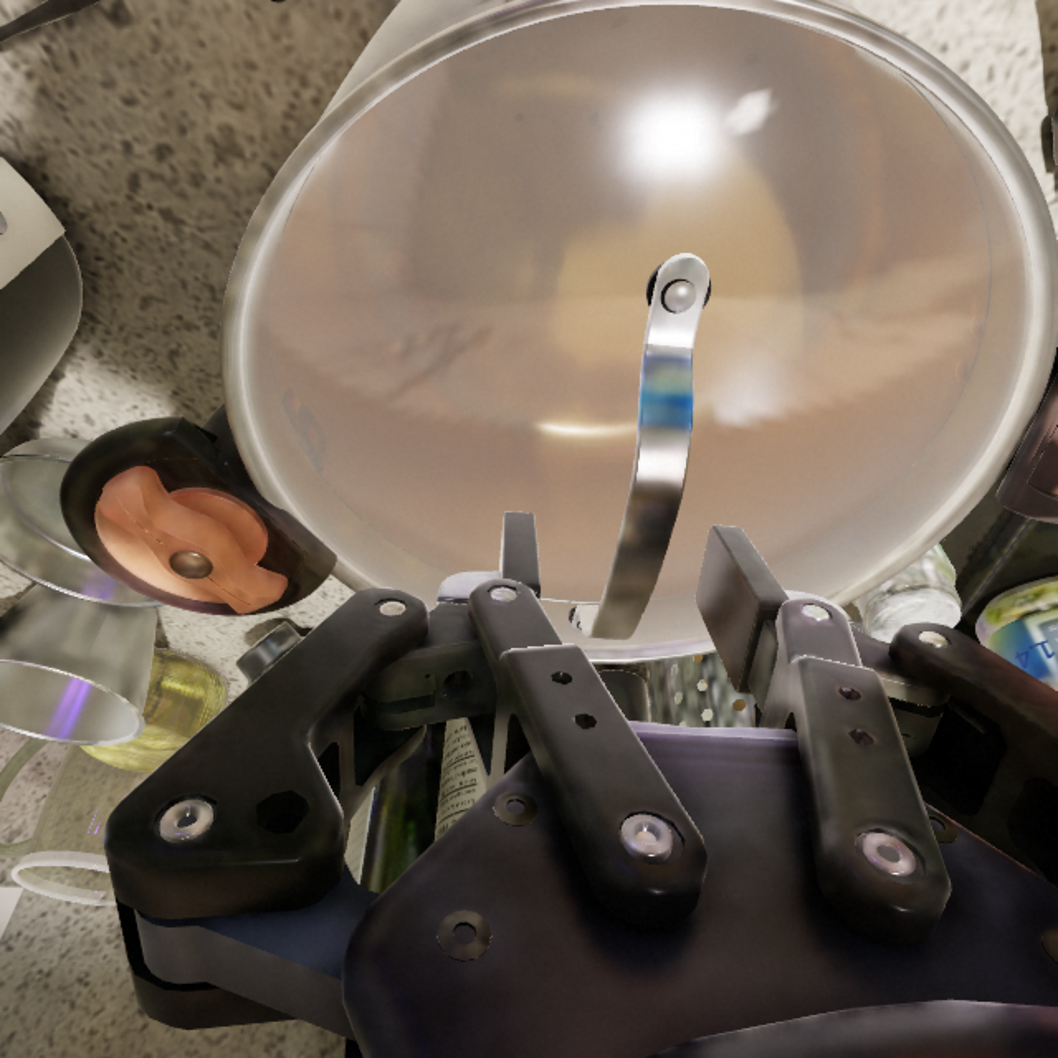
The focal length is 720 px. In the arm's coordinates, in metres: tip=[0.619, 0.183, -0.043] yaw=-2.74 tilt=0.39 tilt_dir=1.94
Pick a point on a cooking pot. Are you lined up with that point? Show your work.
Cooking pot: at (207, 513)
Where the gripper would land: (609, 468)
Offset right in the picture ≈ -0.118 m
Offset up in the picture ≈ -0.043 m
Picture right, in the arm's axes = (cos(yaw), sin(yaw)) = (cos(-2.74), sin(-2.74)) = (-0.920, -0.391)
Picture up, in the arm's axes = (-sin(yaw), cos(yaw)) = (0.391, -0.920)
Move = offset right * picture right + offset up * picture up = -0.118 * (-0.920, -0.391) + (-0.043) * (0.391, -0.920) = (0.092, 0.086) m
New position = tip + move = (0.619, 0.183) + (0.092, 0.086) = (0.711, 0.269) m
Distance to move = sqrt(0.092^2 + 0.086^2) = 0.126 m
Lined up (within 0.02 m)? 0.126 >= 0.02, so no
